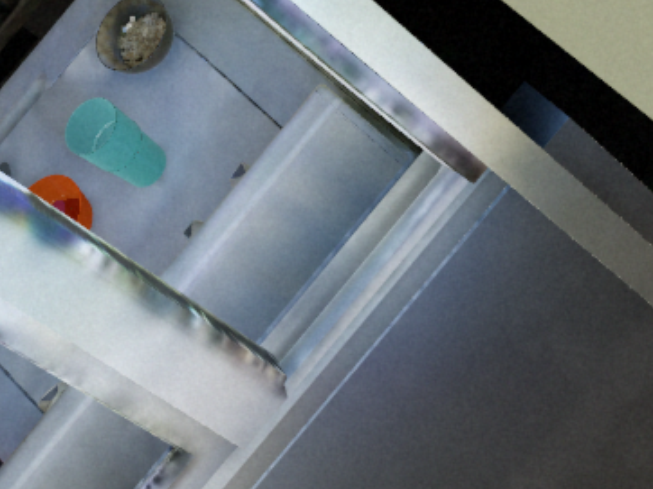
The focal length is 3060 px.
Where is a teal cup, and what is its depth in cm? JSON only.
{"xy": [100, 123], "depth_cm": 424.5}
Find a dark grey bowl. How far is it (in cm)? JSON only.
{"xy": [110, 36], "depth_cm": 437.3}
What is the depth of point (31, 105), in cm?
447.0
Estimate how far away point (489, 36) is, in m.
5.258
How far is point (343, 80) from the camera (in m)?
3.546
